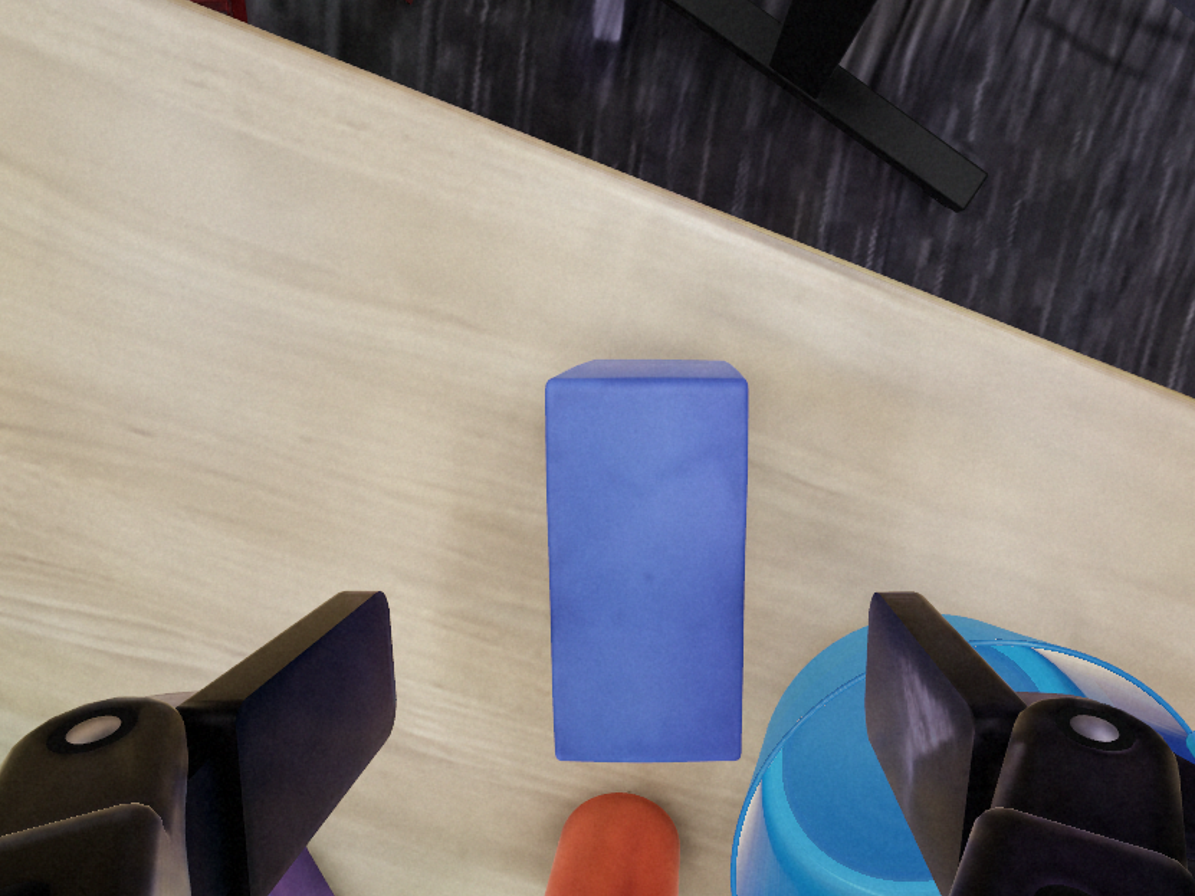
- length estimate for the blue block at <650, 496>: 78 millimetres
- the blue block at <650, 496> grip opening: 36 millimetres
